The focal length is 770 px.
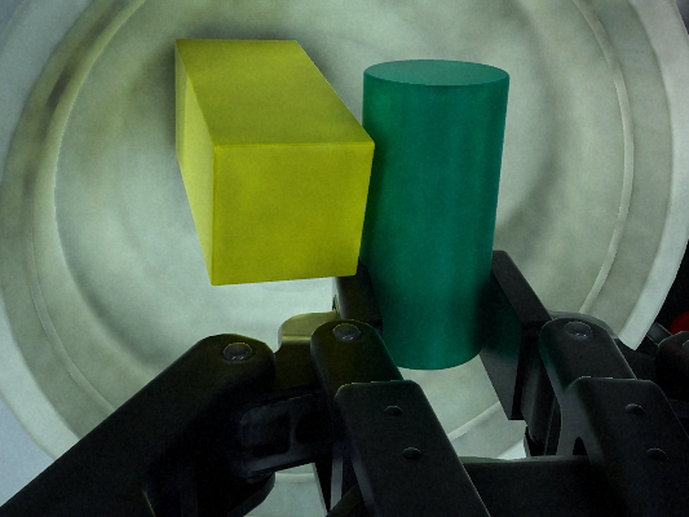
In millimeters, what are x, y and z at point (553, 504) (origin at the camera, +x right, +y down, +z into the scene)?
(26, 30, 95)

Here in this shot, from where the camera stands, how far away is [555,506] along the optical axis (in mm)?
95

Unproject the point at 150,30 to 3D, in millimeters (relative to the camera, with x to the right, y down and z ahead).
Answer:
(-43, -51, 169)

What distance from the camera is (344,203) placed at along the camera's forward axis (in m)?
0.143

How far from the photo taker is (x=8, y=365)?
145 mm

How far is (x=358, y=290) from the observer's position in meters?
0.149

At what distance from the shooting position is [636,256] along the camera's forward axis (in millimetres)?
182

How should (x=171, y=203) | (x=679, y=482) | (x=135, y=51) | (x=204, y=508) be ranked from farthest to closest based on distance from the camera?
(x=171, y=203) → (x=135, y=51) → (x=204, y=508) → (x=679, y=482)

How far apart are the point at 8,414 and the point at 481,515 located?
0.576ft

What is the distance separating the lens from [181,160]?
179 millimetres

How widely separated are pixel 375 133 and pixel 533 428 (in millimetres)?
62

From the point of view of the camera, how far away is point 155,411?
0.351 feet

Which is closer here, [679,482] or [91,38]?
[679,482]

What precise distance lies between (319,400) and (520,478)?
36 millimetres

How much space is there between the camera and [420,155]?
142mm

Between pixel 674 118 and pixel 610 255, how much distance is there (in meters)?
0.038

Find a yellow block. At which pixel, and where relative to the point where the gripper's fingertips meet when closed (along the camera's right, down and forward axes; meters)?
(264, 167), offset (-0.030, -0.022, -0.042)
